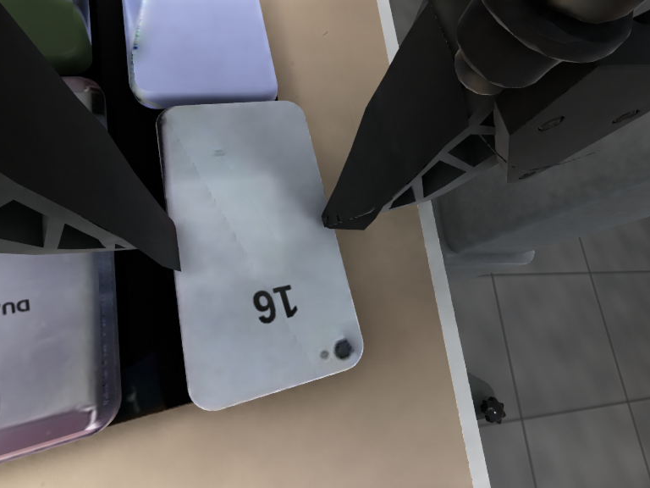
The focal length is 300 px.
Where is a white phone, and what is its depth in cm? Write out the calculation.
Position in the image: (283, 302)
Edge pixels: (243, 102), (278, 391)
Span in pixels = sqrt((278 - 243)^2 + (391 - 102)^2) = 291 px
True span: about 11.1 cm
Depth = focal length * true span / span in pixels = 300 * 11.1 / 291 = 11.4 cm
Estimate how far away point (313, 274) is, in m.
0.110
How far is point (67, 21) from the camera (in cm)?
13.0
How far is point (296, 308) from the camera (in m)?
0.105
